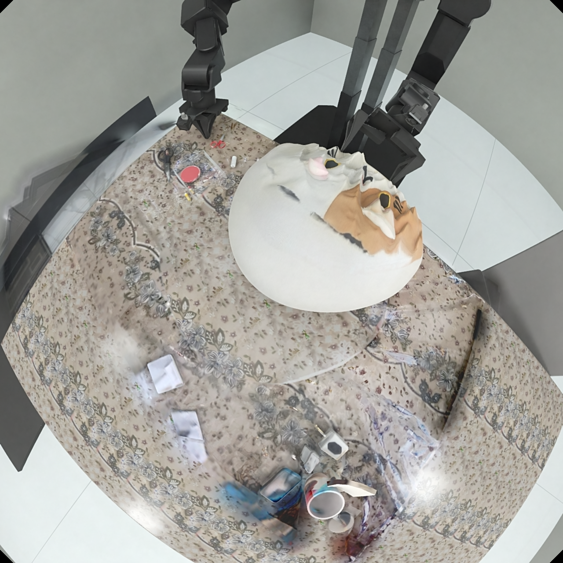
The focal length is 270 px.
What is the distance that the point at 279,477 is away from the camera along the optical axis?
1.273 feet

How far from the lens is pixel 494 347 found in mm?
482

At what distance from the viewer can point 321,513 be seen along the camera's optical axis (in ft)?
1.043

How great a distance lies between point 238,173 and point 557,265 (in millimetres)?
886

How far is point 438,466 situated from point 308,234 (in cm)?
55.5

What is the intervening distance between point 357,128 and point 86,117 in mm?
1581

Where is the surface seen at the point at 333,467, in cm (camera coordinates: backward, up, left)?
(-41.4, -35.1, -9.8)

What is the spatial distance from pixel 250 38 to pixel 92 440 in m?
2.585

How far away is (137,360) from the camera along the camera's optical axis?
453 millimetres

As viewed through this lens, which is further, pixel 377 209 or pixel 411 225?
pixel 411 225

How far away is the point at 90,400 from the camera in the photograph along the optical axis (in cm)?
42.2

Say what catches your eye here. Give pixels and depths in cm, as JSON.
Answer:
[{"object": "clear plastic container", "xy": [207, 165], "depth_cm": 56.8}, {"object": "curved cream slab", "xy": [351, 490], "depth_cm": 31.7}, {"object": "white card", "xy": [187, 422], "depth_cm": 42.4}]

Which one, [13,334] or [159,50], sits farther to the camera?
[159,50]

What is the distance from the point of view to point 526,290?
58.3 cm

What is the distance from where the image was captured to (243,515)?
1.244ft

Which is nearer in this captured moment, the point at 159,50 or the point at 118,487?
the point at 118,487

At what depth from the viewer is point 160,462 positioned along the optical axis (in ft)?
1.316

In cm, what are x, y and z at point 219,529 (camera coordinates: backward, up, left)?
(-36.6, -50.0, 12.5)
